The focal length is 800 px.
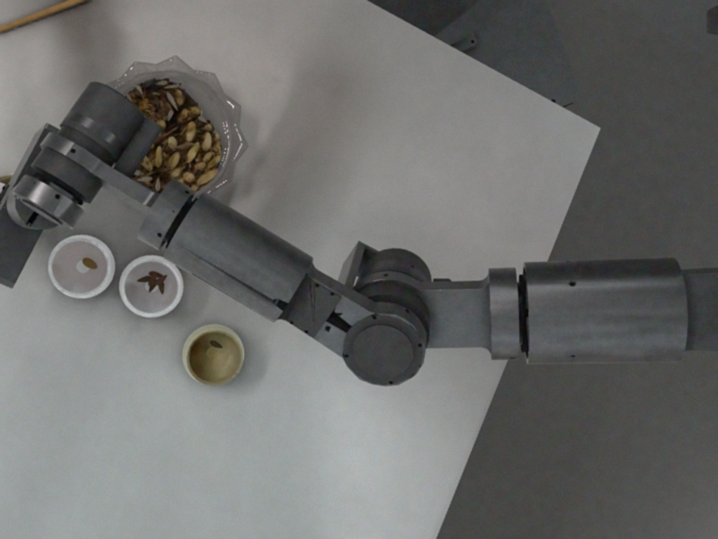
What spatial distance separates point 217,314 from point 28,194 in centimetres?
41.2

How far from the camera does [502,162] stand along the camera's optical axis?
1.131m

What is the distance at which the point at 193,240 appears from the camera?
67.4 centimetres

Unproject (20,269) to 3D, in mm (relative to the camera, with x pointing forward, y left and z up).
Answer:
(798, 338, 0)

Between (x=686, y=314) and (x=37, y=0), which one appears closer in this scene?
(x=686, y=314)

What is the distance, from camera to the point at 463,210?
1.118m

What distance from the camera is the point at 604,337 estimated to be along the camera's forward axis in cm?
71.0

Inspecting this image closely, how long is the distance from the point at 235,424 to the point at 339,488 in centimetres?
16.8

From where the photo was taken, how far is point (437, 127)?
43.57 inches

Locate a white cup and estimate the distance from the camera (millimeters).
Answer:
[88,280], 994 millimeters

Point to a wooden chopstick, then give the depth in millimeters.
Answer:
(66,5), 980 millimeters

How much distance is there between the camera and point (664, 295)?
70.0 cm

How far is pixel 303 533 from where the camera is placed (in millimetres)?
1072

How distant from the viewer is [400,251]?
0.830 meters

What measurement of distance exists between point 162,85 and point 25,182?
37.5cm

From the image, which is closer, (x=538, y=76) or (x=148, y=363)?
(x=148, y=363)

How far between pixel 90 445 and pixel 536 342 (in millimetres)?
595

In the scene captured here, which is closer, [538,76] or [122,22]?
[122,22]

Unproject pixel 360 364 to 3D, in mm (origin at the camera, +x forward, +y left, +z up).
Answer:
(730, -2, -87)
